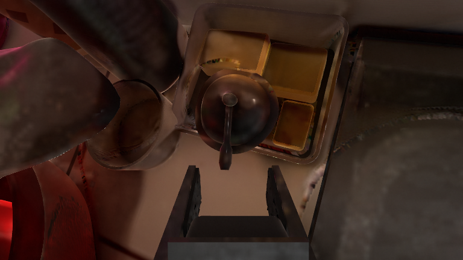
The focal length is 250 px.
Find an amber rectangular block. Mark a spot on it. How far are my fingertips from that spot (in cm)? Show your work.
Where the fingertips would meet: pixel (233, 183), depth ~ 15.1 cm
Amber rectangular block: pixel (309, 63), depth ~ 18.6 cm
Forward = object depth - fingertip depth = 18.6 - 15.1 = 3.5 cm
Right of the fingertips ~ 5.7 cm
Down from the fingertips ~ -8.2 cm
Total distance = sqrt(forward**2 + right**2 + down**2) = sqrt(3.5**2 + 5.7**2 + (-8.2)**2) = 10.6 cm
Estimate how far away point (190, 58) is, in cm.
21.9
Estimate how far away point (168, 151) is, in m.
0.21
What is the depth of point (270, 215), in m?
0.13
